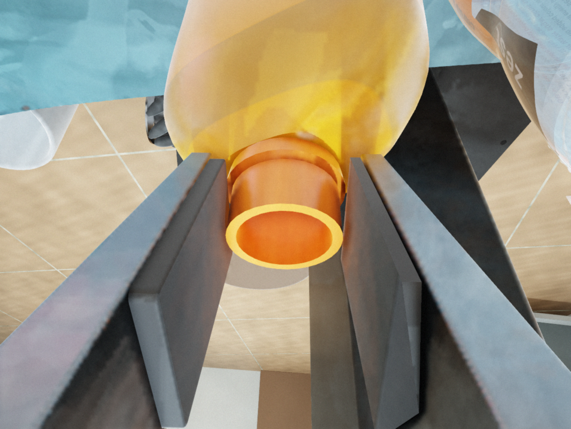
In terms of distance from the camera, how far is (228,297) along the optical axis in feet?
5.607

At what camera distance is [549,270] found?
1.429 metres

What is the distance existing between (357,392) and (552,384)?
208 millimetres

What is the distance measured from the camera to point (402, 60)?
76 millimetres

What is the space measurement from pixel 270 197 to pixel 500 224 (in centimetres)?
135.0

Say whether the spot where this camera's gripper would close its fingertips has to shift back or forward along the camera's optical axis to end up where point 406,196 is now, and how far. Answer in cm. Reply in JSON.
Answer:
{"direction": "back", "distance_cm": 2.3}

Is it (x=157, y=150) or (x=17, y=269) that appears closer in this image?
(x=157, y=150)

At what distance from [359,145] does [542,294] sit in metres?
1.932

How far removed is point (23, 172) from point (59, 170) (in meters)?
0.113

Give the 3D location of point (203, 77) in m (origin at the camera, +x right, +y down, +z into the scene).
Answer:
(-0.020, -0.034, 0.088)

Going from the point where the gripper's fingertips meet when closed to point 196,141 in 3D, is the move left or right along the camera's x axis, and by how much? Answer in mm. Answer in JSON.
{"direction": "left", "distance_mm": 21}

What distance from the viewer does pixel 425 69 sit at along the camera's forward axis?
8.6 centimetres

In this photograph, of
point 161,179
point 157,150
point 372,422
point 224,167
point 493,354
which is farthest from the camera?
point 161,179

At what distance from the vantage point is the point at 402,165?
324 mm

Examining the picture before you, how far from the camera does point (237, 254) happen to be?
75 mm

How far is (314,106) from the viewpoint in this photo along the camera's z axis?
0.230 ft

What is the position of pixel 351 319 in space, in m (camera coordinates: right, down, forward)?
(0.044, 0.069, 0.237)

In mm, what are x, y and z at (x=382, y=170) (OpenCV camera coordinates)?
(17, -8, 63)

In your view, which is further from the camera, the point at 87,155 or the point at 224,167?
the point at 87,155

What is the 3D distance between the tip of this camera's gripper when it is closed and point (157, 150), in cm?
98.5

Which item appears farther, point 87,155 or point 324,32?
point 87,155

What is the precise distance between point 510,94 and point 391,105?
554mm

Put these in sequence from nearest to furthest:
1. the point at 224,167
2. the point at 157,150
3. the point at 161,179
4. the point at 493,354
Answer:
1. the point at 493,354
2. the point at 224,167
3. the point at 157,150
4. the point at 161,179

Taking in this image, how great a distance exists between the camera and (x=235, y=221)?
0.066 m

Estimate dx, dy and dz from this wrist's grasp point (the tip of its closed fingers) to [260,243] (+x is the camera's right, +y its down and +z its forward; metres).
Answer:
(-0.006, 0.008, 0.003)

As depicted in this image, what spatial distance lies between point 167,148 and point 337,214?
97.9 centimetres

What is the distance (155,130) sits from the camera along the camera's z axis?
0.705 m
